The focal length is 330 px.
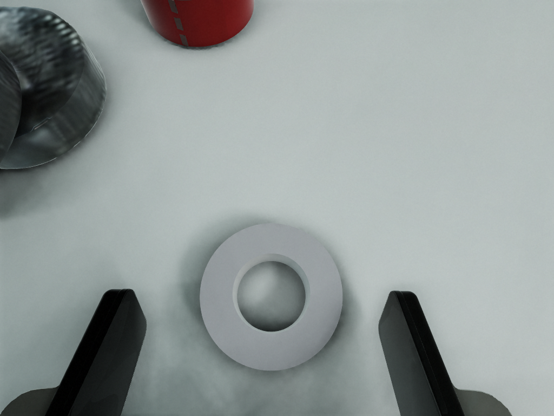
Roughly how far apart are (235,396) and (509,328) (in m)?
0.102

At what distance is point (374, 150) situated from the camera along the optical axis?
0.144 meters

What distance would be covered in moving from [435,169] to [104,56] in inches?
6.24

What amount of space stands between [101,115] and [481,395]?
16.5 centimetres

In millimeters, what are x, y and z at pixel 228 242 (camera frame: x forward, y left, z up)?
(112, 16, -12)

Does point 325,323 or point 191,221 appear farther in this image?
point 191,221

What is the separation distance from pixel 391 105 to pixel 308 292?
94mm

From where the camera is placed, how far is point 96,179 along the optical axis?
13.8 cm

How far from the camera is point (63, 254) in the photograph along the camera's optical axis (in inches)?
5.03

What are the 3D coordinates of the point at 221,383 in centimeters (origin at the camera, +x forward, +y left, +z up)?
(11.5, 1.9, -6.0)

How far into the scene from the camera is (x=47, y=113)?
12.2 centimetres

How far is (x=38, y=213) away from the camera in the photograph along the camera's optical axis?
0.133 metres

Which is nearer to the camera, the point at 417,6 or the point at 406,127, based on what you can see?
the point at 406,127

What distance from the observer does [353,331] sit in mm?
121

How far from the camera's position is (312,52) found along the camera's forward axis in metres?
0.160

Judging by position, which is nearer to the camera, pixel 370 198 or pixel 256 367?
pixel 256 367

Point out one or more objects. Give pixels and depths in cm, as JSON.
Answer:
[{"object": "white tape roll", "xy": [309, 329], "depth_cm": 10.4}]

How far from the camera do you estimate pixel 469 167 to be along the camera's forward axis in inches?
5.61
